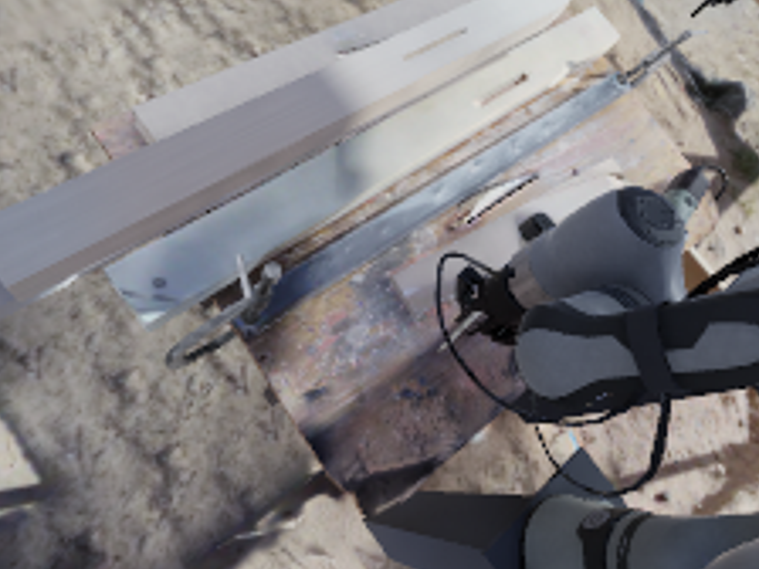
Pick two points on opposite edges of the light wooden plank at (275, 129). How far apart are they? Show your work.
Actual size ≈ 9.7 cm
Edges: (260, 95), (289, 161)
Apparent size = √((289 - 260)² + (161 - 95)²) = 72 px
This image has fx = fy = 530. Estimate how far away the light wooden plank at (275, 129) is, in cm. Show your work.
Distance from the camera = focal length · actual size / apparent size = 530 · 9.7 / 72 = 71.4 cm
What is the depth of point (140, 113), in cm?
70.2
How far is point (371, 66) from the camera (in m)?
0.796
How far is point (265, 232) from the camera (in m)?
0.699
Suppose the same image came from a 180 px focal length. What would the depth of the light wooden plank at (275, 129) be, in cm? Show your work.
Distance from the camera = focal length · actual size / apparent size = 180 · 9.7 / 72 = 24.2 cm
